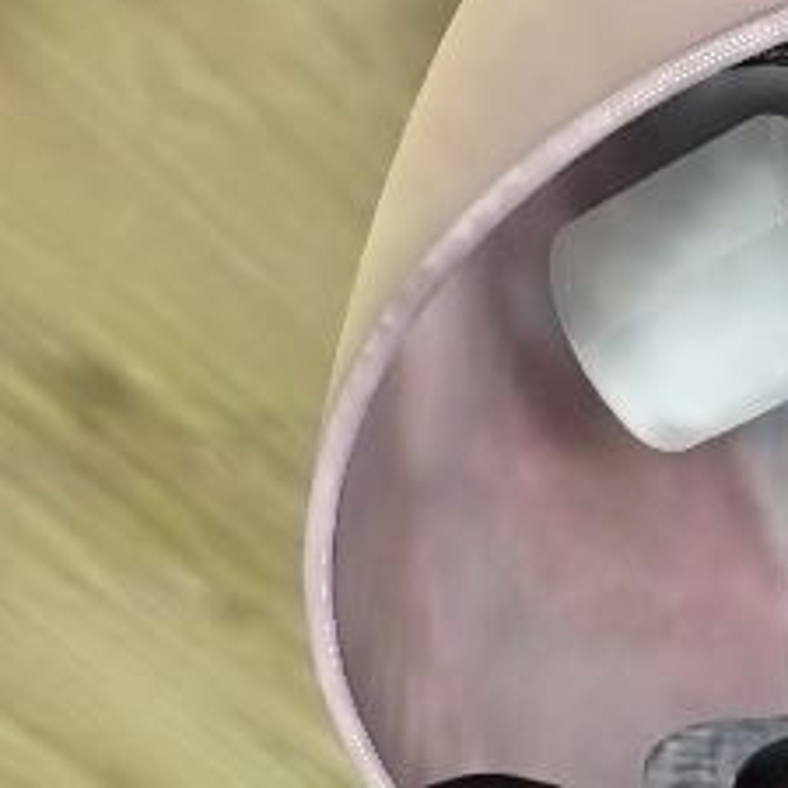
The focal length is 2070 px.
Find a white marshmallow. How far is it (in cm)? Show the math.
Location: (681, 295)
Opposite edges: (656, 172), (777, 403)
Apparent span = √((777 − 656)² + (403 − 172)²) = 261 px
True span ≈ 2.8 cm
Depth = focal length × true span / apparent span = 2070 × 2.8 / 261 = 22.2 cm
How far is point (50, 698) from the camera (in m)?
0.304
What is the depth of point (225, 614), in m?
0.293
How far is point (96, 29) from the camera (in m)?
0.235
